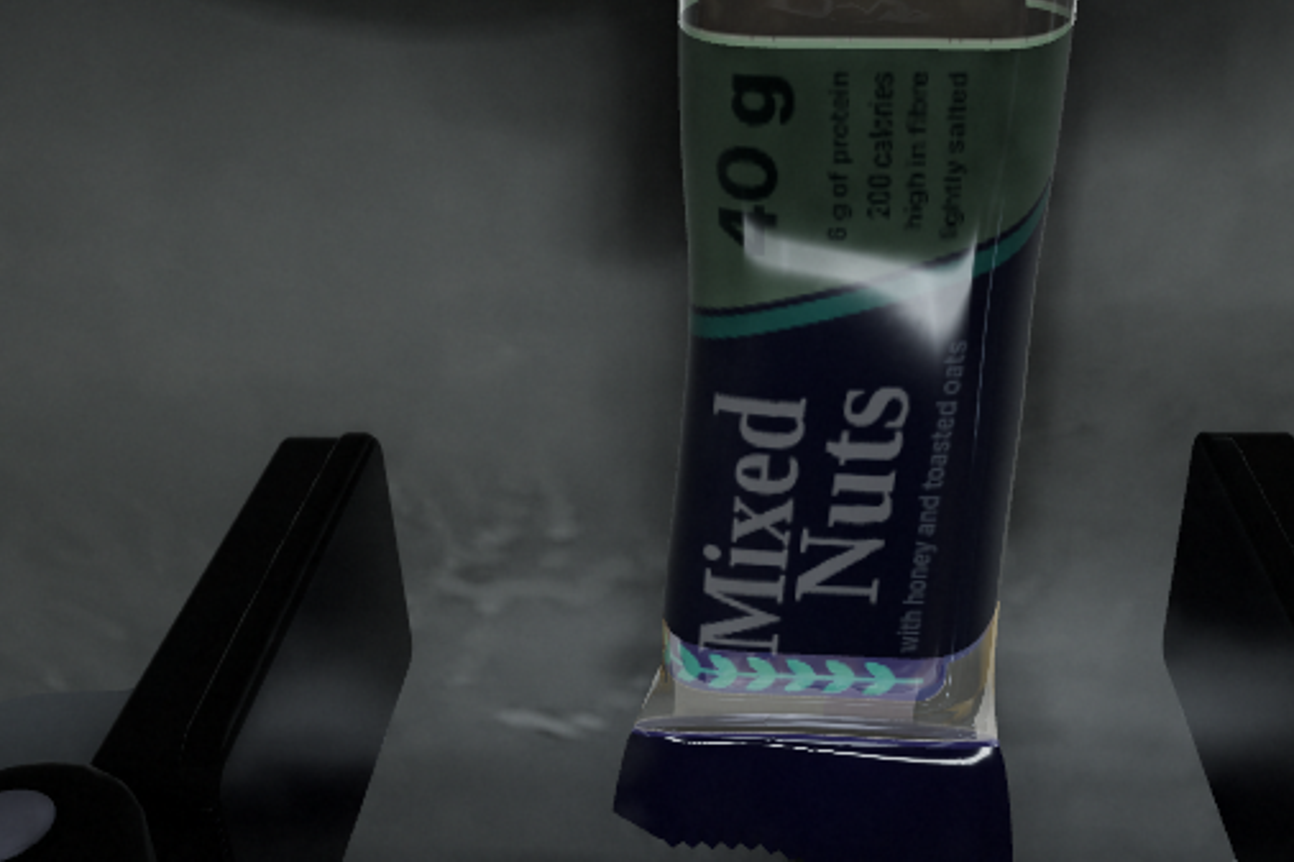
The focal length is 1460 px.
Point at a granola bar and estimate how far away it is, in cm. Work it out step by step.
Pixel: (824, 349)
Opposite edges: (685, 381), (1022, 407)
Size in the image = √((1022 − 685)² + (407 − 381)²) = 338 px
Actual size ≈ 3.3 cm
Depth = focal length × actual size ÷ size in the image = 1460 × 3.3 ÷ 338 = 14.3 cm
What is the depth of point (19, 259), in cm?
15.0
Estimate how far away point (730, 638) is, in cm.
14.8
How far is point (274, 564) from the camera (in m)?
0.092
